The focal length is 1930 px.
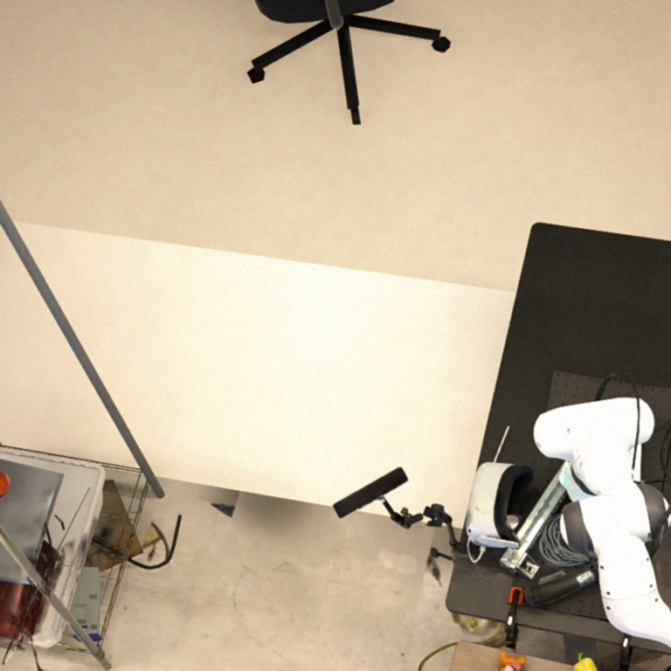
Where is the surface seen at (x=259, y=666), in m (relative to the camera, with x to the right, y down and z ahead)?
(-0.205, 0.895, 5.230)

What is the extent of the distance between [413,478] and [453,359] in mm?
384

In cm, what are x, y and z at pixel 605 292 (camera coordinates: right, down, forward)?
(66.2, -10.6, 474.7)

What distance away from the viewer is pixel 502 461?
15.042ft

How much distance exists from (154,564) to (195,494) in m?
0.235

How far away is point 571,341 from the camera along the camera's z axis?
4.701m

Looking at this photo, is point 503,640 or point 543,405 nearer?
point 543,405

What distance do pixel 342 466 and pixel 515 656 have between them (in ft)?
3.898

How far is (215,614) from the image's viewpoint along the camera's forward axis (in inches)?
209.28

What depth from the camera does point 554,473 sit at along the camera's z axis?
454.0 centimetres

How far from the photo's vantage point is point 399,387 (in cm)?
555.5

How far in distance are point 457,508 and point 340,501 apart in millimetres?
1192

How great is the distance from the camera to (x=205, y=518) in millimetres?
5451

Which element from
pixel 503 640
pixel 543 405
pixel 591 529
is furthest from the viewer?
pixel 503 640

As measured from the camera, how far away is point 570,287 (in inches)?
187.63

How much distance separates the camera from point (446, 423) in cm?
548.3

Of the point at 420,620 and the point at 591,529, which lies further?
the point at 420,620
